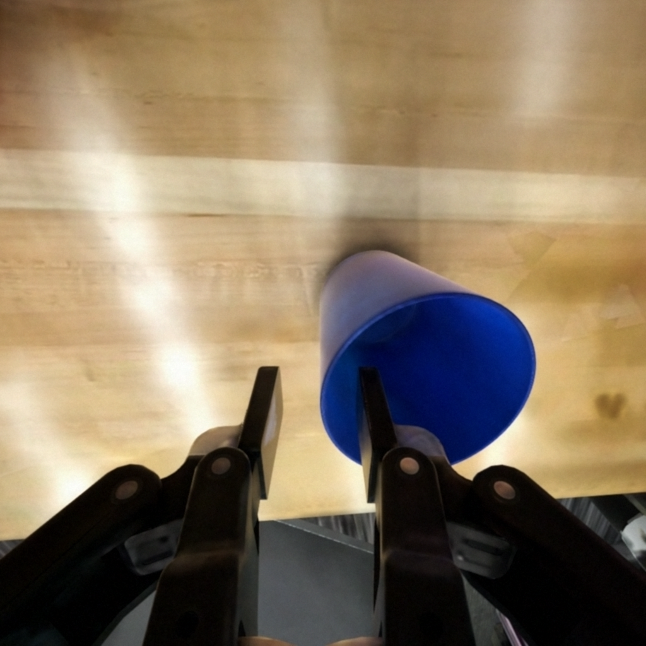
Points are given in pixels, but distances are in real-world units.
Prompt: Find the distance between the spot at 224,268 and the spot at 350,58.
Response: 4.7in.

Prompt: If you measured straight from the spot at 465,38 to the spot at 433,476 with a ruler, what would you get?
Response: 7.4in.

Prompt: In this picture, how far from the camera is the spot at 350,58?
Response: 6.0in.

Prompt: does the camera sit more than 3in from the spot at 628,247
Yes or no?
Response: Yes.

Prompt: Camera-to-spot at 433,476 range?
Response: 2.8in.

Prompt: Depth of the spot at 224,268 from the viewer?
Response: 7.4in.

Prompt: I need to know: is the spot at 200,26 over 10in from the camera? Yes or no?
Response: No.

